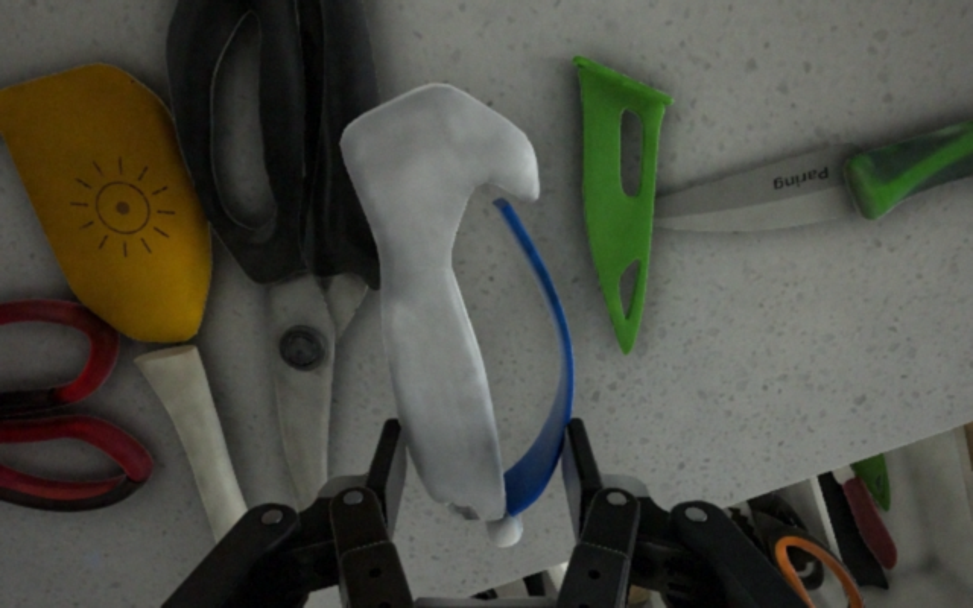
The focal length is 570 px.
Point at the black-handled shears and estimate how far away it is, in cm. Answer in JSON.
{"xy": [300, 70], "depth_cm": 18.7}
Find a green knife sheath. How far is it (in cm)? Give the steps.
Pixel: (621, 218)
Opposite edges: (622, 74), (641, 318)
Size in pixels = sqrt((641 - 622)^2 + (318 - 74)^2) = 245 px
Actual size: about 8.6 cm
Distance from the camera = focal length * actual size / size in pixels = 570 * 8.6 / 245 = 20.0 cm
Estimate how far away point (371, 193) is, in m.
0.148
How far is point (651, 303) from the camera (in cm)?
22.5
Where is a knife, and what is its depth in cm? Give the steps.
Pixel: (864, 174)
Opposite edges: (808, 152), (821, 220)
Size in pixels = sqrt((821 - 808)^2 + (220 - 152)^2) = 69 px
Actual size: about 2.6 cm
Distance from the camera = focal length * actual size / size in pixels = 570 * 2.6 / 69 = 21.5 cm
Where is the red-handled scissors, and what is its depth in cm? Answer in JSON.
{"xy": [133, 481], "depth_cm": 23.8}
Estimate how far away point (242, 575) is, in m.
0.121
